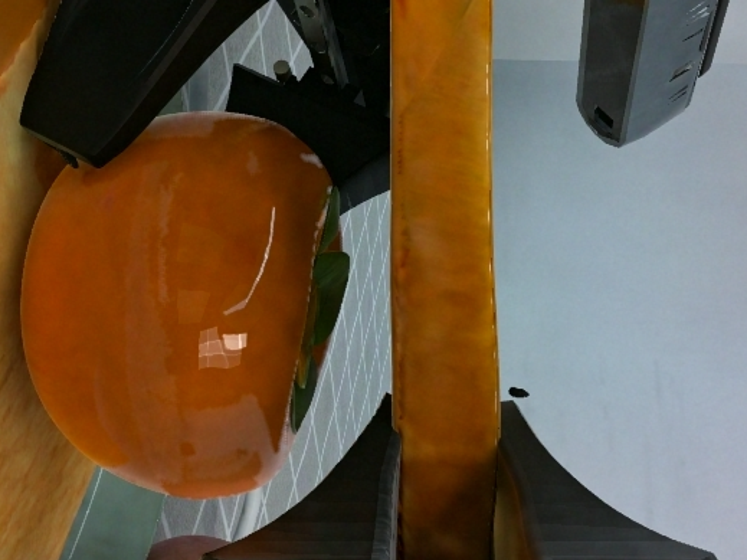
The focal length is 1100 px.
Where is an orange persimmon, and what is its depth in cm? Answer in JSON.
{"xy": [203, 297], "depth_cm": 19.1}
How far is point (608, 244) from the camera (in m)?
1.206
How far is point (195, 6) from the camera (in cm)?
20.3
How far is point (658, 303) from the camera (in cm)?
112.9
